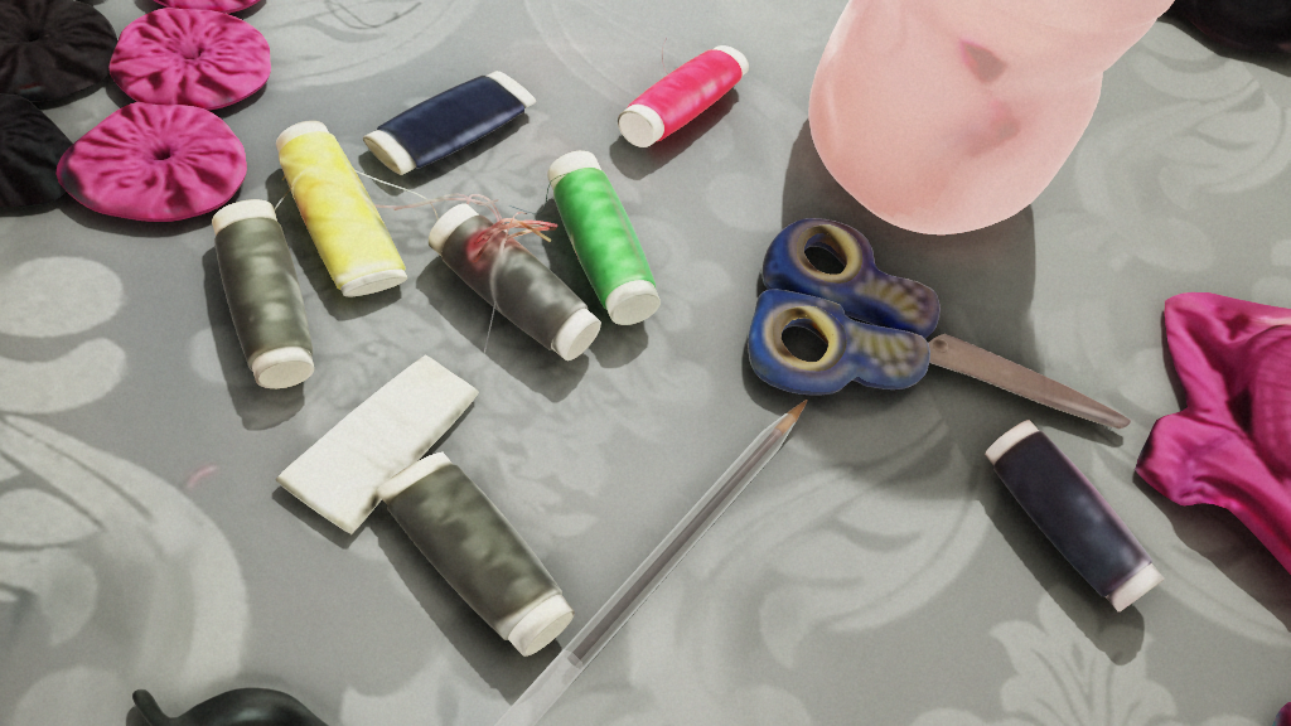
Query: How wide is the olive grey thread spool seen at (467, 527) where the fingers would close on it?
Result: 0.9 inches
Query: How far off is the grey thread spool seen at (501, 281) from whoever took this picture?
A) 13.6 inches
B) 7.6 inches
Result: A) 13.6 inches
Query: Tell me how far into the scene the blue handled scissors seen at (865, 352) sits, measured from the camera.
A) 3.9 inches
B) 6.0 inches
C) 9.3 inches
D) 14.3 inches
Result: D) 14.3 inches
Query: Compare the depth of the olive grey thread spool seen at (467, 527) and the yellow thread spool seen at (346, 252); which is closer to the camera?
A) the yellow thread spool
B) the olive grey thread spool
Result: B) the olive grey thread spool
